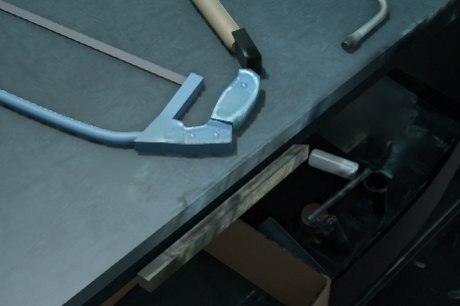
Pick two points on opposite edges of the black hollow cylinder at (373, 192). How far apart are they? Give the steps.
True size ≈ 4.1 cm
Edge pixels: (361, 191), (386, 193)
Size in the image = sqrt((386 - 361)^2 + (193 - 191)^2) = 25 px
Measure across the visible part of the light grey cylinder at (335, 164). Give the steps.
True size ≈ 8.4 cm
Edge pixels: (309, 156), (357, 172)
Size in the image = sqrt((357 - 309)^2 + (172 - 156)^2) = 51 px
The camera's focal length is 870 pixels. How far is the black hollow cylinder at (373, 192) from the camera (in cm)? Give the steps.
Distance = focal length * true size / size in the image = 870 * 4.1 / 25 = 142.7 cm
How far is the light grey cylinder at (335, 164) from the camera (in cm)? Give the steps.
Distance = focal length * true size / size in the image = 870 * 8.4 / 51 = 143.3 cm
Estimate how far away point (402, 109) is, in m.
1.620
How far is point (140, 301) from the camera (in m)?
1.405
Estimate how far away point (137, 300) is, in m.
1.406
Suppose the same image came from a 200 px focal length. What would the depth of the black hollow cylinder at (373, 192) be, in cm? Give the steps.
Distance = focal length * true size / size in the image = 200 * 4.1 / 25 = 32.8 cm
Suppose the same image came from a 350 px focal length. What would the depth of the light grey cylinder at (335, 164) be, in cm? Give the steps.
Distance = focal length * true size / size in the image = 350 * 8.4 / 51 = 57.6 cm
